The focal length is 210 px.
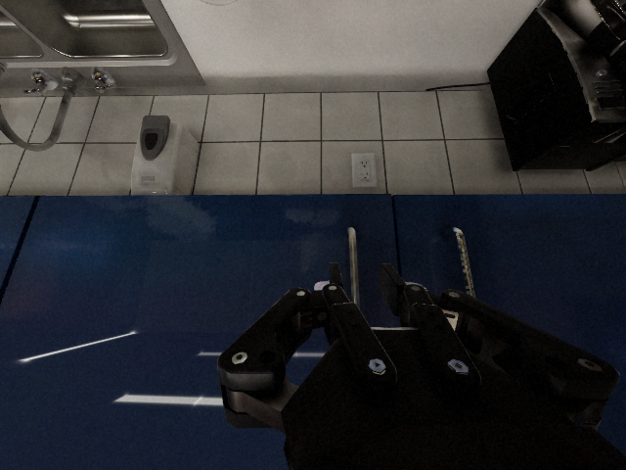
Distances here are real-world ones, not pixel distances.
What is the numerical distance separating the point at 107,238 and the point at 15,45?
995 mm

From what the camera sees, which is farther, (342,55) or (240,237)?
(342,55)

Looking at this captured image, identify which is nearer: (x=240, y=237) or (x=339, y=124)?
(x=240, y=237)

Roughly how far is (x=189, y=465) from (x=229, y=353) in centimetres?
21.1

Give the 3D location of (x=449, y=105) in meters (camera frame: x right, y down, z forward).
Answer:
(0.467, -0.443, 0.721)

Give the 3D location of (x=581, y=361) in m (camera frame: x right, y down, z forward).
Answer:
(0.092, 0.043, 0.072)

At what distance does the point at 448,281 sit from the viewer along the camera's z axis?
0.224 m

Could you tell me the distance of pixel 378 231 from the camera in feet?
0.776

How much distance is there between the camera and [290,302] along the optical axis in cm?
10.9

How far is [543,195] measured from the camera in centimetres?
24.5

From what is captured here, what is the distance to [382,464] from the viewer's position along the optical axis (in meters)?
0.034

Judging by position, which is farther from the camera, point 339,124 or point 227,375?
point 339,124

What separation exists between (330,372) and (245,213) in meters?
0.207

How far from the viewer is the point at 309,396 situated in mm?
65

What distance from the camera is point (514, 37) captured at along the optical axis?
0.574 metres

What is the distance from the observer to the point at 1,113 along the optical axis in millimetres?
477

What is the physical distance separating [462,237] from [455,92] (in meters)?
0.807
